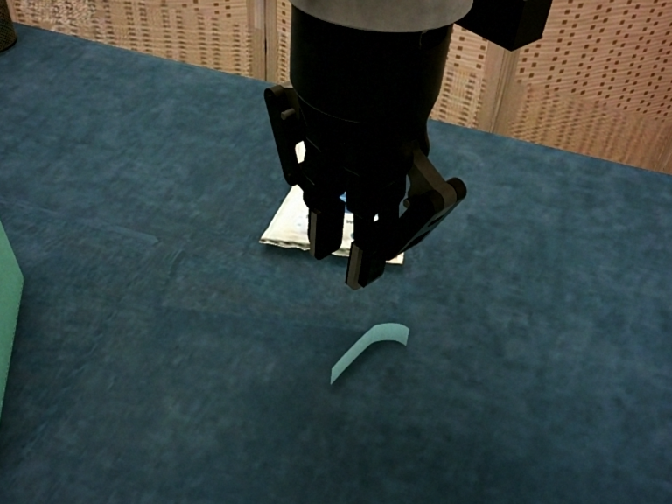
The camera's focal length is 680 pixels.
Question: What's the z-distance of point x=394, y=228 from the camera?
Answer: 350 millimetres

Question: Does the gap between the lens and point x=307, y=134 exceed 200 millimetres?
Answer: Yes

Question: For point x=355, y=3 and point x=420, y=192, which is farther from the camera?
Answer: Point x=420, y=192

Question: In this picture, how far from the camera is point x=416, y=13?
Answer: 270 millimetres

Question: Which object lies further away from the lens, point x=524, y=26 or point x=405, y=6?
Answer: Point x=524, y=26

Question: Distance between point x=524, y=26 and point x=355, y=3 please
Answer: 100 millimetres

